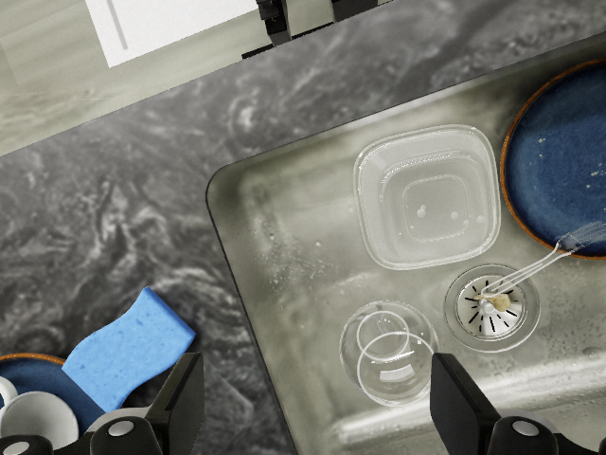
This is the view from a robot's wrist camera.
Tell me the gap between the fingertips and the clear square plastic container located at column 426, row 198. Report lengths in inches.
Estimated at 13.9 in.
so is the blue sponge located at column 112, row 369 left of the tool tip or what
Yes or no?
yes
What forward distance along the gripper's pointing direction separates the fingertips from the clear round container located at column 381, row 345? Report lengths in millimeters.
I'd say 394 mm.
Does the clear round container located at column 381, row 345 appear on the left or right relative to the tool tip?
Going by the photo, right.
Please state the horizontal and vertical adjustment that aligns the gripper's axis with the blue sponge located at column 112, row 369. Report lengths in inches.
The alignment correction needed for the blue sponge located at column 112, row 369 in the end effector's frame is 7.4 in left and 4.9 in down.
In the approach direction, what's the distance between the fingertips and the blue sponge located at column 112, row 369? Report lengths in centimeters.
Looks like 25.2 cm.
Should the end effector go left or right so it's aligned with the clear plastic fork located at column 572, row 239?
Should be right.
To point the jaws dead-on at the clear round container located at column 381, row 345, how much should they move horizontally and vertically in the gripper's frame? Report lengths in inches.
Move the gripper 3.9 in right and 6.4 in down.
